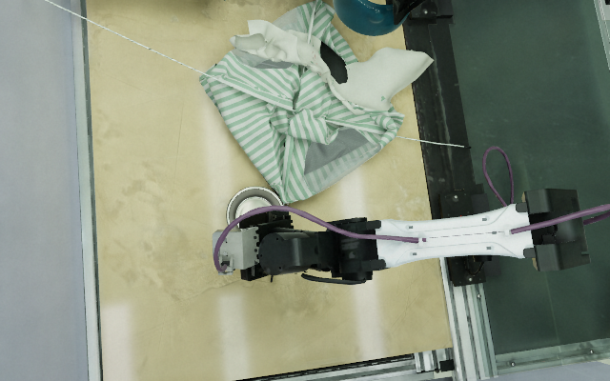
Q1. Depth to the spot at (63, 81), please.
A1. About 83.5 centimeters

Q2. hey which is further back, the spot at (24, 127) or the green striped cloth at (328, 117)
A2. The green striped cloth at (328, 117)

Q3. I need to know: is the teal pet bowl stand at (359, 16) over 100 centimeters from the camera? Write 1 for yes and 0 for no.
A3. 0

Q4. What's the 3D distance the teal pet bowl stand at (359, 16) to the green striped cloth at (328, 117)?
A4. About 21.8 centimeters

